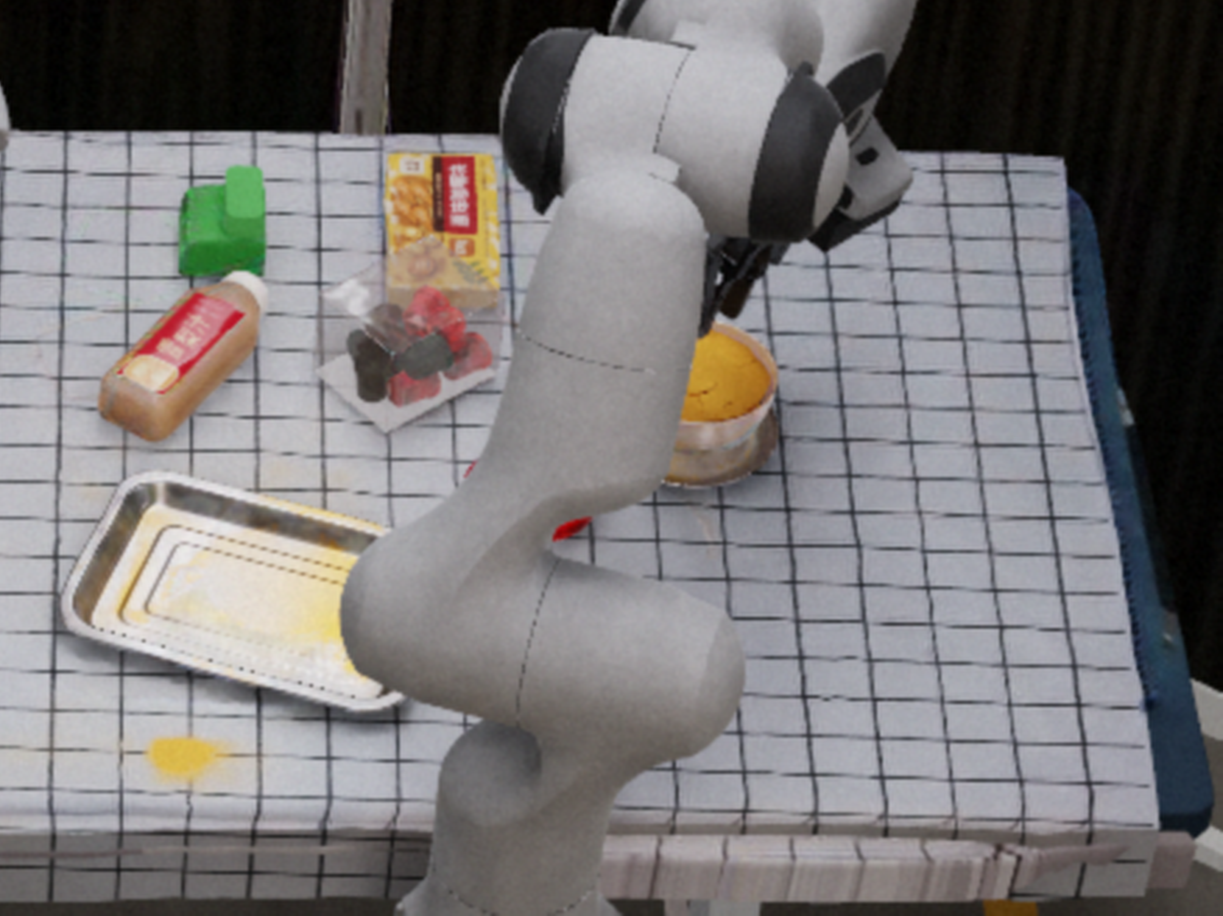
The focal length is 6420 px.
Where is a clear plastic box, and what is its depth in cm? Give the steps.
Pixel: (453, 308)
Edges: (321, 377), (496, 289)
Size in pixels = sqrt((496 - 321)^2 + (377 - 289)^2) = 196 px
Real size ≈ 14.4 cm
Distance = focal length * real size / size in pixels = 6420 * 14.4 / 196 = 471.7 cm
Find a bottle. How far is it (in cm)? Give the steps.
Pixel: (180, 358)
Edges: (149, 329), (211, 391)
Size in pixels = sqrt((211 - 149)^2 + (391 - 329)^2) = 88 px
Real size ≈ 6.4 cm
Distance = focal length * real size / size in pixels = 6420 * 6.4 / 88 = 466.9 cm
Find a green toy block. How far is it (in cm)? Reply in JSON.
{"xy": [230, 210], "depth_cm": 473.5}
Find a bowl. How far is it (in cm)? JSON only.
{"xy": [685, 445], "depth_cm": 461.1}
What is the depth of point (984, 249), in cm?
484.2
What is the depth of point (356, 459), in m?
4.626
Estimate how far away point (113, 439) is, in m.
4.623
